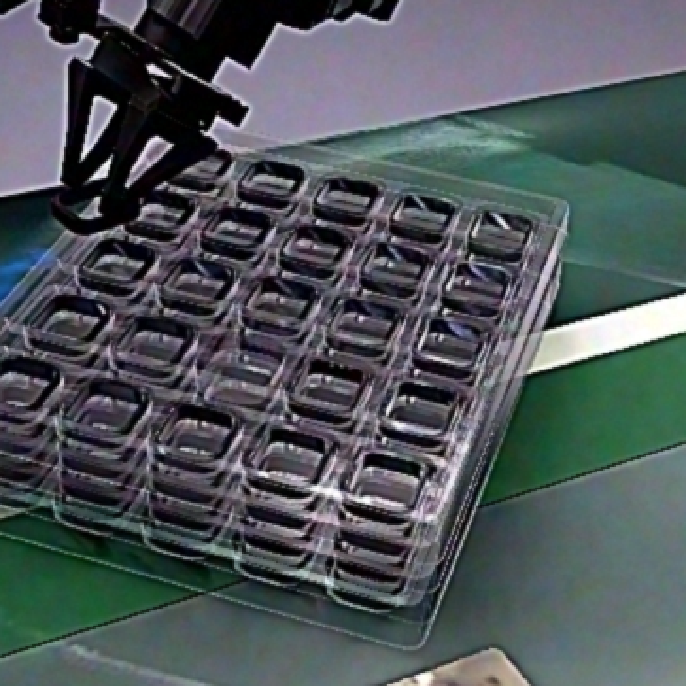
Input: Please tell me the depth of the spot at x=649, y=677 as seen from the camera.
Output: 37.2 in
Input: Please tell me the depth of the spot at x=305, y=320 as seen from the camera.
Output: 42.2 in
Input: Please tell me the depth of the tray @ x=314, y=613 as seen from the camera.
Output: 37.4 in
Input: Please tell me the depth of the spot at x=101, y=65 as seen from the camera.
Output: 40.7 in
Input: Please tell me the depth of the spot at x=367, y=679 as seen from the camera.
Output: 36.4 in
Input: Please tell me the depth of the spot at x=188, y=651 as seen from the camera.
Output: 36.6 in
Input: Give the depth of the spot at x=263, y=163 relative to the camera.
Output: 48.2 in
